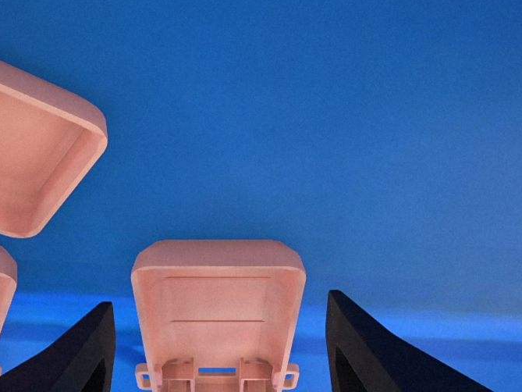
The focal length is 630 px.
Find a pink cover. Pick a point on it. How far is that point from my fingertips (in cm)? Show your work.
Where the fingertips would meet: at (220, 315), depth ≈ 16.6 cm
Pink cover: at (223, 311), depth ≈ 18.4 cm
Ahead = object depth − fingertip depth = 18.4 − 16.6 = 1.8 cm
Right of the fingertips ≈ 0.1 cm
Down from the fingertips ≈ 0.3 cm
Total distance = √(ahead² + right² + down²) = √(1.8² + 0.1² + 0.3²) = 1.8 cm
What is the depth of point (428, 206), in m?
0.149
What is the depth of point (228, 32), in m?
0.110
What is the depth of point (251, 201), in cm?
14.7
